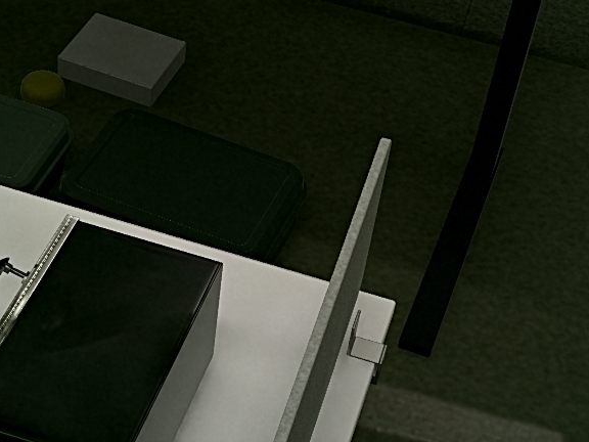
| closest to lens, the spot at (291, 150) or the spot at (126, 323) | the spot at (126, 323) |
| camera-nearest of the spot at (373, 23) and the spot at (462, 276) | the spot at (462, 276) |
| depth of the spot at (233, 239) | 2.86 m |
